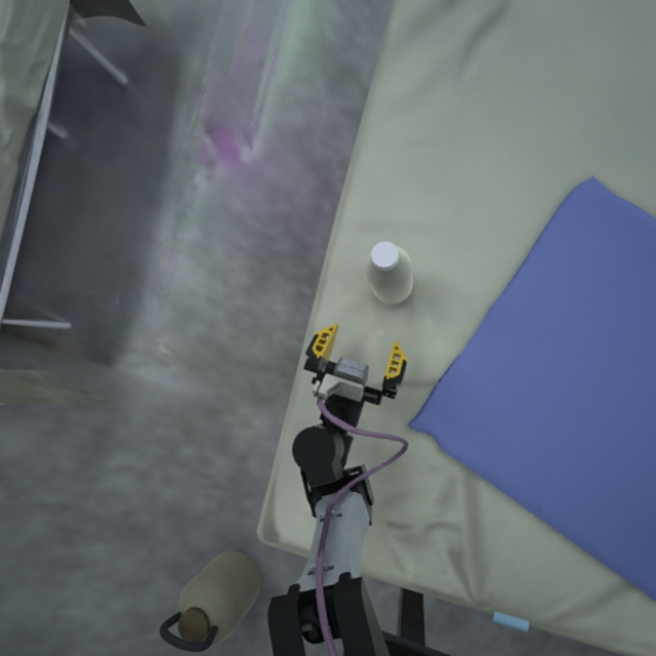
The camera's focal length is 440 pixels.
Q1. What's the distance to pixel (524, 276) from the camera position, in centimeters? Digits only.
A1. 71.5

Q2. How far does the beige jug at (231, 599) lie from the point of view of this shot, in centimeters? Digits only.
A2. 106.1

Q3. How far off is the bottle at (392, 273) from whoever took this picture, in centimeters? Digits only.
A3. 59.8

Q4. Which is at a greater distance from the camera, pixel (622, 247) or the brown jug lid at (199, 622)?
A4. brown jug lid at (199, 622)

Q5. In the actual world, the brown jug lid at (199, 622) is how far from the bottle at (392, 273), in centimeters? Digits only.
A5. 92.7

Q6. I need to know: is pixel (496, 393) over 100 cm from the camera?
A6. nope

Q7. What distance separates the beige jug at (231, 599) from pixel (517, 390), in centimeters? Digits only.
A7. 84.8

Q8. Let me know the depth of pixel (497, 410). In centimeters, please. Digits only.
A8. 70.1

